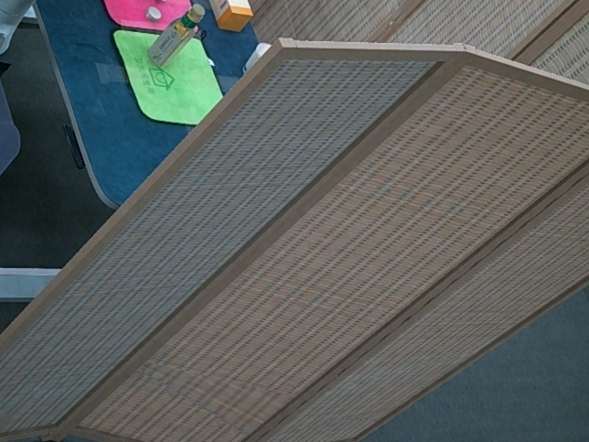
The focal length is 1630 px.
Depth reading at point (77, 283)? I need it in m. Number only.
3.43
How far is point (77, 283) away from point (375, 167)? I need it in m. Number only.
0.68
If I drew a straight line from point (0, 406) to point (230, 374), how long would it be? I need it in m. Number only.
0.59
